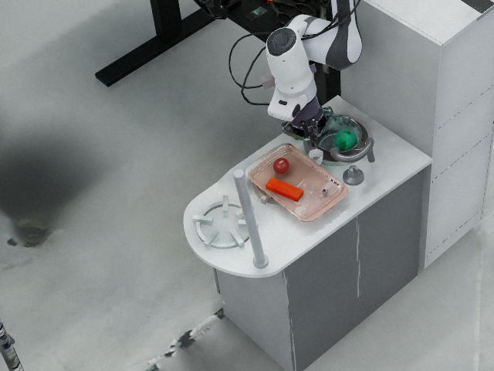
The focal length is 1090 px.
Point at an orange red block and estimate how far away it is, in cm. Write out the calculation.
Location: (285, 188)
Edge pixels: (267, 182), (301, 196)
Size in pixels = √((301 - 267)² + (196 - 182)²) = 37 px
Real size ≈ 9.0 cm
Distance = focal length · real size / size in pixels = 1090 · 9.0 / 37 = 265.1 cm
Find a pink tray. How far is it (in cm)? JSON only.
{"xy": [308, 172], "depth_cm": 259.3}
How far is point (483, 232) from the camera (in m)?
3.068
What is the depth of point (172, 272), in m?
3.072
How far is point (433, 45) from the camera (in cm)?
236.1
